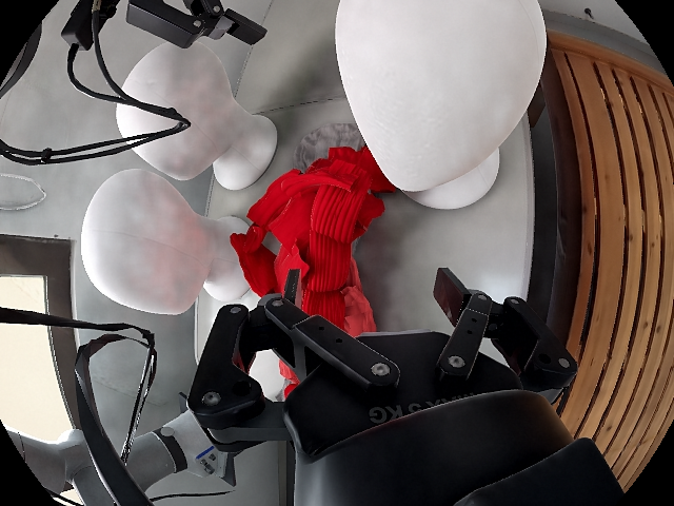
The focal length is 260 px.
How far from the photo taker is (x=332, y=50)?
408 millimetres

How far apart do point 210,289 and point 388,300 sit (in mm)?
319

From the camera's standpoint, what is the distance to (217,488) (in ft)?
2.36

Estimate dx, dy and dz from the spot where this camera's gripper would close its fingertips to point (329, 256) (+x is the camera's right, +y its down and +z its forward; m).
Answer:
(-0.030, -0.010, 0.117)

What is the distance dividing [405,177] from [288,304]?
0.15 m

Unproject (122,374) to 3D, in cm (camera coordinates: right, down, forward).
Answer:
(-57.6, 32.7, 47.1)

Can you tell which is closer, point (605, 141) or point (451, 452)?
point (451, 452)

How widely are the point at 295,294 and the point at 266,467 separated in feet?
5.09

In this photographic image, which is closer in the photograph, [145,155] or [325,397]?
[325,397]

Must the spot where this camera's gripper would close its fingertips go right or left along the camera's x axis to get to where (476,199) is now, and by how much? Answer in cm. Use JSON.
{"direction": "right", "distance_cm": 15.9}

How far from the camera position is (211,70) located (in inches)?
10.04

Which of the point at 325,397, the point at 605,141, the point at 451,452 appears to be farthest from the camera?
the point at 605,141

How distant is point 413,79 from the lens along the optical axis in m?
0.11

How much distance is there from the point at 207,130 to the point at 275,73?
0.28 metres

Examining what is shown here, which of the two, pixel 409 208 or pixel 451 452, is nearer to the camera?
pixel 451 452

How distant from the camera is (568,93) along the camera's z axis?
376 millimetres

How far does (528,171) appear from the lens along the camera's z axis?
277mm

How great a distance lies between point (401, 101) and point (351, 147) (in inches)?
10.14

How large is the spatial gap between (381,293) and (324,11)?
0.64 m

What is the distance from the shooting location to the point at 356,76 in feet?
0.44

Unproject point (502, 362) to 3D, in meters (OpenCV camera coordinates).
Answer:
(0.224, 0.147, 0.278)

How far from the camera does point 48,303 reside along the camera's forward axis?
0.34 meters

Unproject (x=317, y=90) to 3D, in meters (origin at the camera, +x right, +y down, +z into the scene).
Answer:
(-0.036, -0.304, 0.417)

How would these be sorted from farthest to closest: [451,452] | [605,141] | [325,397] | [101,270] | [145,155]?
[605,141], [145,155], [101,270], [325,397], [451,452]

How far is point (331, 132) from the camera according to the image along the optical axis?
38.8 cm

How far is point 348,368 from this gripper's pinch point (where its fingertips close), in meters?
0.10

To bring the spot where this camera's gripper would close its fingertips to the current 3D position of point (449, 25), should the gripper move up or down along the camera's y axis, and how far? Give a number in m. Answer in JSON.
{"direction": "up", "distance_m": 0.122}
